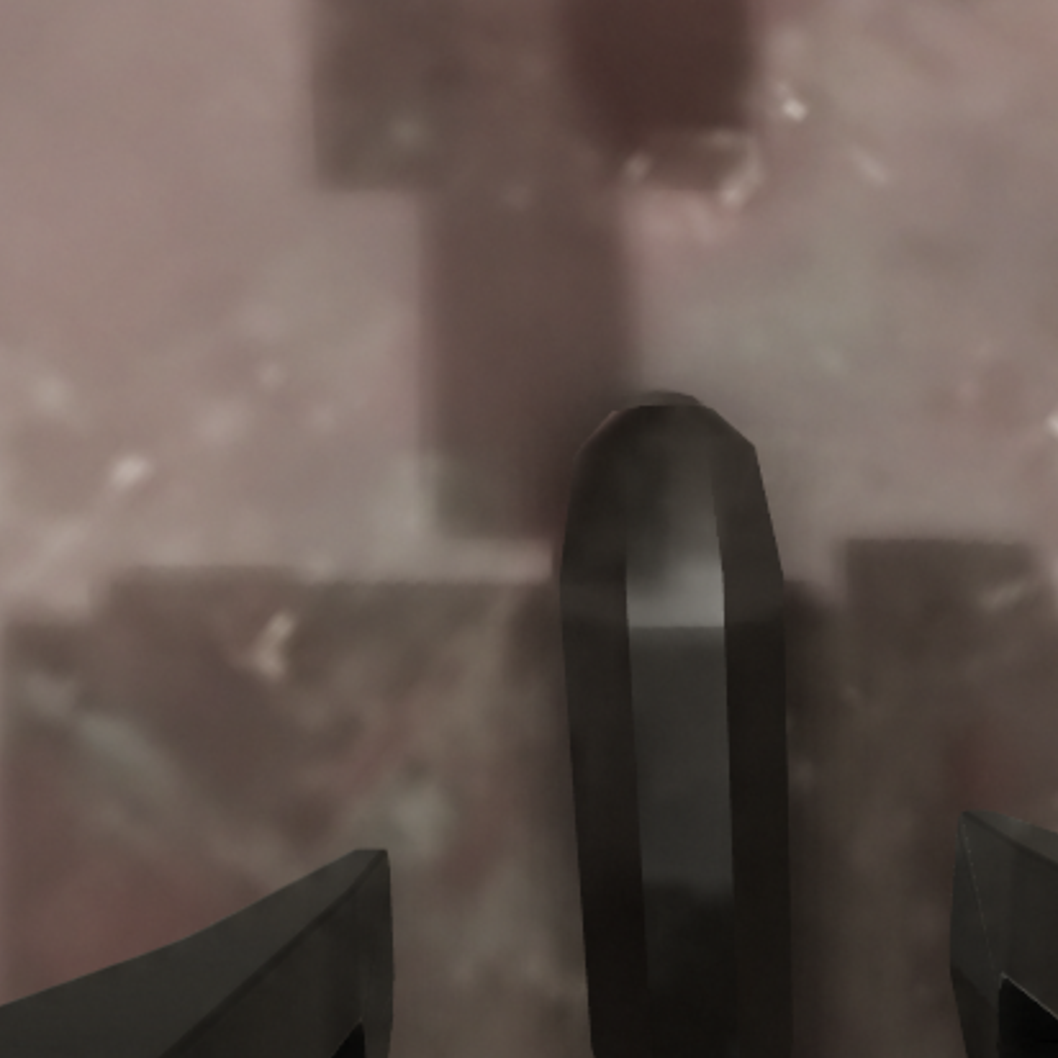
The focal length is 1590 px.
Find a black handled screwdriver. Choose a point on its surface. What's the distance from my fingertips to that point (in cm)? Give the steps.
Where the fingertips would meet: at (672, 903), depth ≈ 12.7 cm
Black handled screwdriver: at (663, 897), depth ≈ 13.5 cm
Ahead = object depth − fingertip depth = 13.5 − 12.7 = 0.8 cm
Right of the fingertips ≈ 0.0 cm
Down from the fingertips ≈ 0.2 cm
Straight-line distance = √(ahead² + right² + down²) = √(0.8² + 0.0² + 0.2²) = 0.8 cm
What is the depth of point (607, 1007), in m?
0.137
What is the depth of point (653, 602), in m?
0.138
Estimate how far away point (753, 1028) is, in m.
0.135
